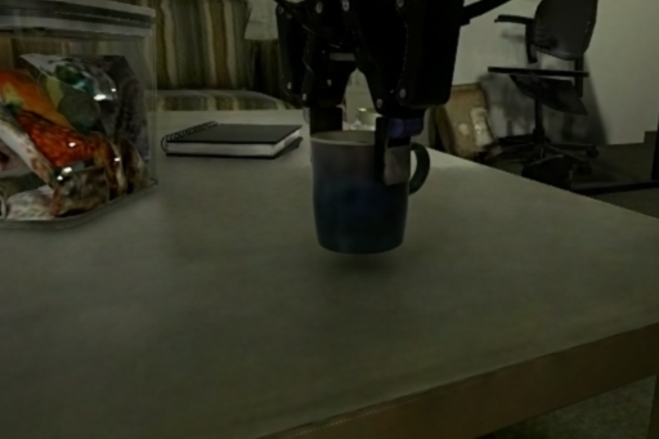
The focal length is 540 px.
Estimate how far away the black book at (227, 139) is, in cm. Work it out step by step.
Physical size ≈ 19.3 cm
Endpoints: (162, 137), (300, 142)
Apparent size = √((300 - 162)² + (142 - 137)²) = 138 px
Depth = focal length · physical size / apparent size = 540 · 19.3 / 138 = 75.5 cm
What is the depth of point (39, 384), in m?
0.21
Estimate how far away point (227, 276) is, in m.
0.31
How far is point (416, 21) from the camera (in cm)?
25.7
